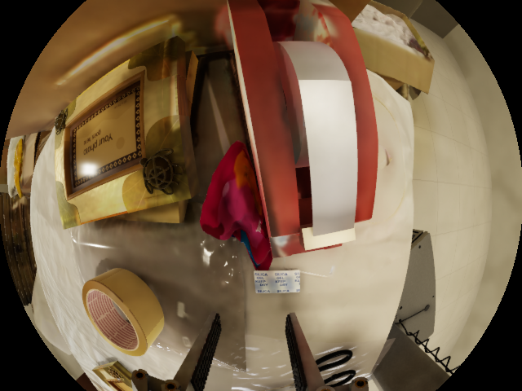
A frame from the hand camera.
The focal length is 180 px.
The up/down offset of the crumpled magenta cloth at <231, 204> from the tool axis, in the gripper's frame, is 4.0 inches up.
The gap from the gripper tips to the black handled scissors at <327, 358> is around 5.4 inches.
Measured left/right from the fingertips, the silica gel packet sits 0.6 inches right.
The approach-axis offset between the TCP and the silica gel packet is 1.4 inches.
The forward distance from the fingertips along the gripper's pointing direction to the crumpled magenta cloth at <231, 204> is 0.4 inches.
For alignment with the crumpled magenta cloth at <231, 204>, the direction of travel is left.
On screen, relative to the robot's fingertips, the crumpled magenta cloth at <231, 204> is higher.
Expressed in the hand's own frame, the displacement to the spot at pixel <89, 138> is 7.6 inches left, 6.8 inches up and 0.2 inches forward.
